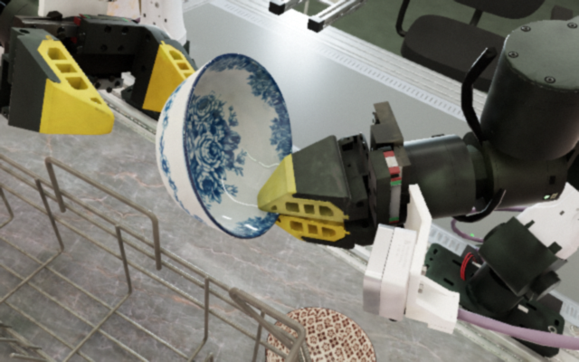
In terms of distance to the camera, which is greater: the grey wire dish rack located at (235, 300) or the surface at (1, 289)? -> the surface at (1, 289)
How far away from the viewer does the surface at (145, 322) sit? Use centimetres. -> 53.1 centimetres
Estimate the true distance between the grey wire dish rack located at (235, 300) and the surface at (94, 232). Use centimetres. -> 37.0 centimetres
Which is farther away in this picture, the surface at (440, 29) or the surface at (520, 250)? -> the surface at (440, 29)
Give the depth of the surface at (568, 149) relative to the camera. Use centimetres. -> 25.7 centimetres
